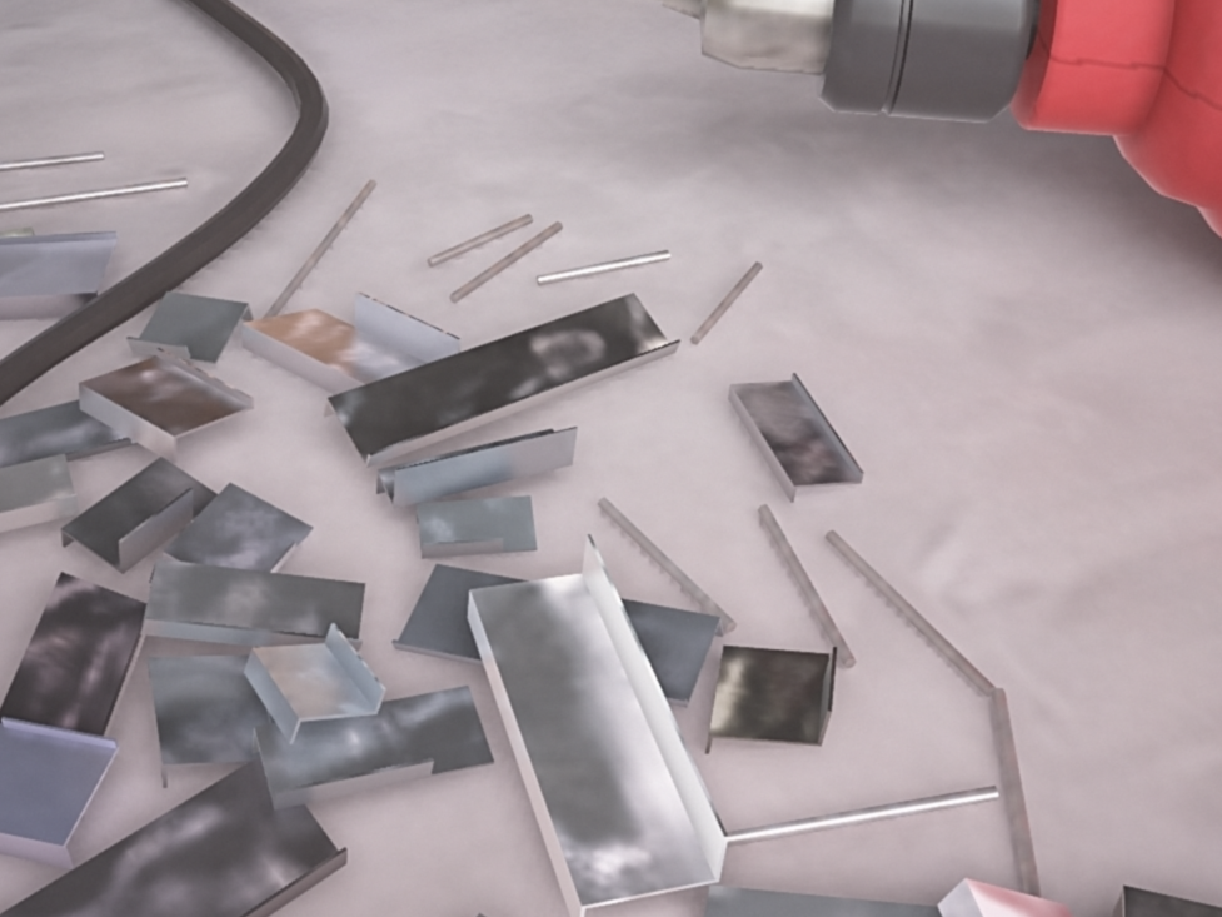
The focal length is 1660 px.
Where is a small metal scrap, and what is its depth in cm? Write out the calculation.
Location: (249, 598)
Endpoints: (148, 596), (361, 620)
Apparent size = sqrt((361 - 148)**2 + (620 - 596)**2) = 214 px
True size ~ 2.9 cm
Depth = focal length * true size / apparent size = 1660 * 2.9 / 214 = 22.5 cm
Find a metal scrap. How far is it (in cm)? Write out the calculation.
Location: (575, 743)
Endpoints: (516, 761), (666, 702)
Apparent size = sqrt((666 - 516)**2 + (761 - 702)**2) = 161 px
True size ~ 2.0 cm
Depth = focal length * true size / apparent size = 1660 * 2.0 / 161 = 20.6 cm
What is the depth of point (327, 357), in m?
0.280
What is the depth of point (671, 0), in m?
0.301
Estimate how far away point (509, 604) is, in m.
0.225
